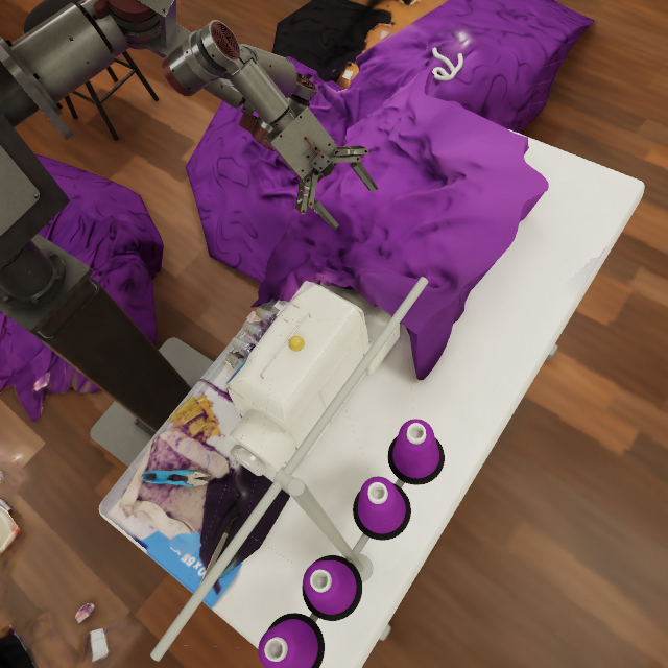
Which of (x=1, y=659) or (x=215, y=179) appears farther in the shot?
(x=215, y=179)

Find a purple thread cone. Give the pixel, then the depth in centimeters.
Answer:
[336,587], 74.4 centimeters

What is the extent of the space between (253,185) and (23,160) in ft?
3.674

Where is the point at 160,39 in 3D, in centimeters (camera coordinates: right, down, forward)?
(-30.7, -52.1, 106.5)

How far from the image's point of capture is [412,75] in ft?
6.259

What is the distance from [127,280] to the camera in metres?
1.946

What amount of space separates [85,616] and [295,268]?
1245 mm

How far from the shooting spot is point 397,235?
3.888 ft

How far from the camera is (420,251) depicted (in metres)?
1.152

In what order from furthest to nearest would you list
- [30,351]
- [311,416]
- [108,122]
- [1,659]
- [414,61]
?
[108,122] > [30,351] > [414,61] > [1,659] > [311,416]

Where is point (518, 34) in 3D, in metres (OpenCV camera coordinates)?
(0.638, -1.035, 2.085)

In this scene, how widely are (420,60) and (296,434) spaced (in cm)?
144.5

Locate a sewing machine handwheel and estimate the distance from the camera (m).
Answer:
[243, 455], 0.970 m

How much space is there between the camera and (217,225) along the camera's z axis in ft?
7.169

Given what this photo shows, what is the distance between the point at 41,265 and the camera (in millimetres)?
1143

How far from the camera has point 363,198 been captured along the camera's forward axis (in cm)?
123.3

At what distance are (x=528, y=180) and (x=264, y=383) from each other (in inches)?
26.73

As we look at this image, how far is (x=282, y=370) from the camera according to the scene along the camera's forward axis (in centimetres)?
92.9

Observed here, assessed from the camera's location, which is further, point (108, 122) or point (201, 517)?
point (108, 122)

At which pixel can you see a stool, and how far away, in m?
[95, 98], 2.405 m
